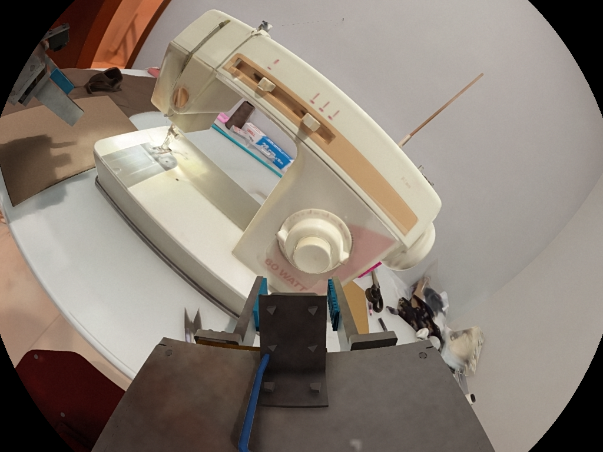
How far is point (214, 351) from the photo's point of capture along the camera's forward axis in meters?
0.089

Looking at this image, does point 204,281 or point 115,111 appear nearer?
point 204,281

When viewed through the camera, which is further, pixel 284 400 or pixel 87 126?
pixel 87 126

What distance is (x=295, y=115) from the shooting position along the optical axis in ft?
0.586

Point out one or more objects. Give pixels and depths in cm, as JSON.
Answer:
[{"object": "white sewing machine", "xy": [311, 212], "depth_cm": 20.9}, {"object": "thin brown rod", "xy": [425, 123], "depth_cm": 21.6}, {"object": "black handled scissors", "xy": [373, 299], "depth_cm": 55.9}]

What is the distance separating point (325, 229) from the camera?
0.654 feet

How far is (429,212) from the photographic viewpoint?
7.87 inches

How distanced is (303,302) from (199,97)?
21.2 centimetres

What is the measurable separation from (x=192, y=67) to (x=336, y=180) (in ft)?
0.604

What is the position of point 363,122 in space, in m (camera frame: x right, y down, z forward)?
(0.055, -0.093, 0.178)

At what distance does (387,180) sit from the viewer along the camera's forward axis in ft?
0.630

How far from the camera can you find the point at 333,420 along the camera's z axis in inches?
2.23

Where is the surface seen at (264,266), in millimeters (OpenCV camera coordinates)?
(-44, 48, 254)

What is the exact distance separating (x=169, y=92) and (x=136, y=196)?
127 millimetres

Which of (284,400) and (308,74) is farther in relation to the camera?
(308,74)

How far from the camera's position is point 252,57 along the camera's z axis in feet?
0.525

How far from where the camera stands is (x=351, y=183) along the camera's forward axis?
7.59 inches

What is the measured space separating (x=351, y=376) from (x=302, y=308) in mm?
38
